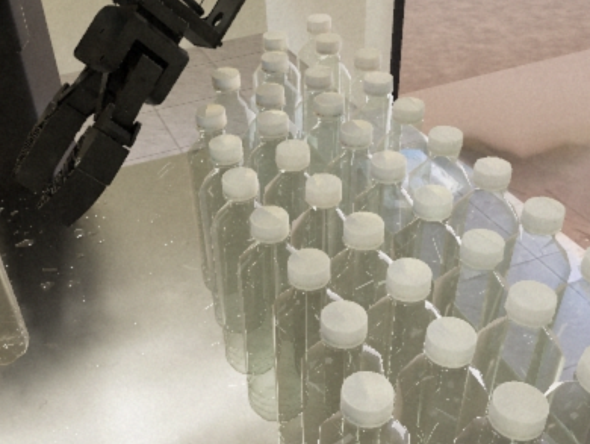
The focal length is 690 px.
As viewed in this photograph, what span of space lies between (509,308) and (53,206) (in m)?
0.309

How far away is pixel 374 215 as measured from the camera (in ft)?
1.716

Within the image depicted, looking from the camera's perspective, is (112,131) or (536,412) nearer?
(536,412)

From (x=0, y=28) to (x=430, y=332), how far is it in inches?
27.43

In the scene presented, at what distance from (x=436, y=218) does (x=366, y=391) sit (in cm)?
19.1

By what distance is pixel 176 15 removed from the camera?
1.659ft

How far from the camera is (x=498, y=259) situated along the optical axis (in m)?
0.493

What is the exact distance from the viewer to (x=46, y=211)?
46.9 cm

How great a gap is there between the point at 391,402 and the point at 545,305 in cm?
12.7

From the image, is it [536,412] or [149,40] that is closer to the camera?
[536,412]

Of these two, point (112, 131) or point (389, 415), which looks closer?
point (389, 415)

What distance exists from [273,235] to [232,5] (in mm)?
183

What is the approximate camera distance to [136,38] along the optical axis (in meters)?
0.482

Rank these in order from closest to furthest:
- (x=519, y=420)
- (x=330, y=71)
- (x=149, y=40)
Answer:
1. (x=519, y=420)
2. (x=149, y=40)
3. (x=330, y=71)

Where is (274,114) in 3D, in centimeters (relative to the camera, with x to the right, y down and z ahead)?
(-2.0, -10.0, 65.6)

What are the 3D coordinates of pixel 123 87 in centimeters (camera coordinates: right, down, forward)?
(-11.8, -9.3, 47.3)

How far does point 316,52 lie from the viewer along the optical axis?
80.3 centimetres

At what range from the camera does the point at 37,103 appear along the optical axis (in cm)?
98.1

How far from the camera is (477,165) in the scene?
0.575m

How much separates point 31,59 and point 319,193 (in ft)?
1.997

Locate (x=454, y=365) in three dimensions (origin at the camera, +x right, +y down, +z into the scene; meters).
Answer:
(0.095, 0.086, 0.421)

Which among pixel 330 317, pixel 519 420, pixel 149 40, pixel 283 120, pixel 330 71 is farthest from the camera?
pixel 330 71

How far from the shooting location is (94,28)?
52.4cm
